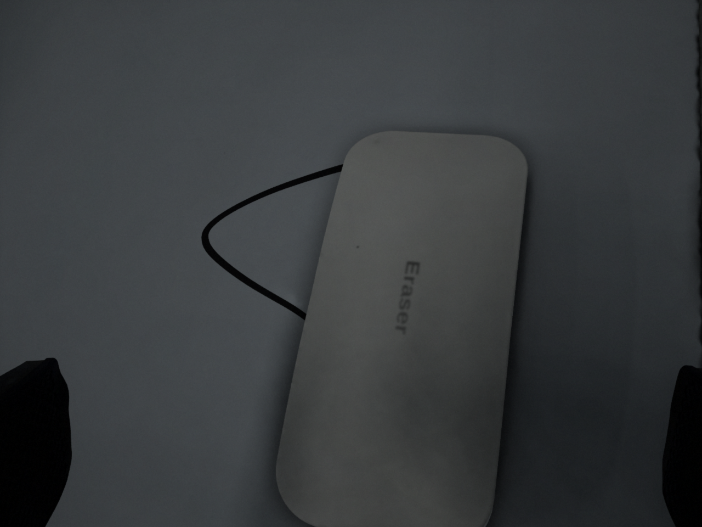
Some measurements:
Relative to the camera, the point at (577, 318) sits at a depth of 226 mm.
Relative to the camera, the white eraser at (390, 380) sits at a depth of 197 mm.
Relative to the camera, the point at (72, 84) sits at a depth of 311 mm.
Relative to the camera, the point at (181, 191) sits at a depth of 275 mm.
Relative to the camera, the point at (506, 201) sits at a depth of 218 mm.
